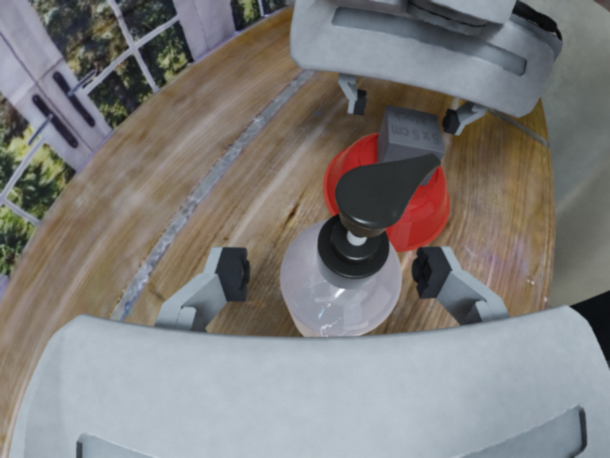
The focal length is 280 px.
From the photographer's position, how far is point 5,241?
0.263m

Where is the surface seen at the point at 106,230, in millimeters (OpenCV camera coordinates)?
(-271, 3, 311)

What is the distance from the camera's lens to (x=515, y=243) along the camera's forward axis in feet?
0.965

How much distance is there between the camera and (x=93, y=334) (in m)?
0.065

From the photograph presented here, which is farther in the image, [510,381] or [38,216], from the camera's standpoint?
[38,216]

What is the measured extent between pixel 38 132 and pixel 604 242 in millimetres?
1556

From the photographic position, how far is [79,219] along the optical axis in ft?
1.053

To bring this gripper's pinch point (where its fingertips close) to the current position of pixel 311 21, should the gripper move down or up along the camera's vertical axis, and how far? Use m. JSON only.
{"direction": "up", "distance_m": 0.143}

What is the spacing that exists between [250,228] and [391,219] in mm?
249

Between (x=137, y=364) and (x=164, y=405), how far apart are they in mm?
15

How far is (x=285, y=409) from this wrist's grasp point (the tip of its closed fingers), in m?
0.074

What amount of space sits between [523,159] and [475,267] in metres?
0.249

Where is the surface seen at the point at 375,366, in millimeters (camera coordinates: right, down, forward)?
(18, 35, 63)

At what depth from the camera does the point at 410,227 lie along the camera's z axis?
10.84 inches

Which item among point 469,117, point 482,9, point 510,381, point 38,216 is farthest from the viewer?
point 38,216

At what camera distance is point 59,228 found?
12.39 inches

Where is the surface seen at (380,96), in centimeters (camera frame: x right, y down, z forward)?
(12.4, -21.9, 41.2)

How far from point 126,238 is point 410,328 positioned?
352 millimetres

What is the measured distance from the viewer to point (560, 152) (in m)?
0.534

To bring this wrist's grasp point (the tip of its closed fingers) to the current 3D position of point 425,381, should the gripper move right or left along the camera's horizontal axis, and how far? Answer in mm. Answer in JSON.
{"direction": "right", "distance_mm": 18}

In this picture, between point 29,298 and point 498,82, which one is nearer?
point 498,82

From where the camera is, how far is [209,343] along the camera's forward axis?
6.8cm

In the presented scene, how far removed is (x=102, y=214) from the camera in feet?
1.060

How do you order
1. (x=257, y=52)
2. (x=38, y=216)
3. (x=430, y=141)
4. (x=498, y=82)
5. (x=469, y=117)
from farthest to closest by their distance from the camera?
1. (x=257, y=52)
2. (x=38, y=216)
3. (x=430, y=141)
4. (x=469, y=117)
5. (x=498, y=82)

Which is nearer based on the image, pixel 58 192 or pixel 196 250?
pixel 196 250

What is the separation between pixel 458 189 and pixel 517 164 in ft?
0.502

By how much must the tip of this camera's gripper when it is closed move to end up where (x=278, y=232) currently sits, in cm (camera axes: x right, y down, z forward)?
(-4.2, -0.8, 18.6)
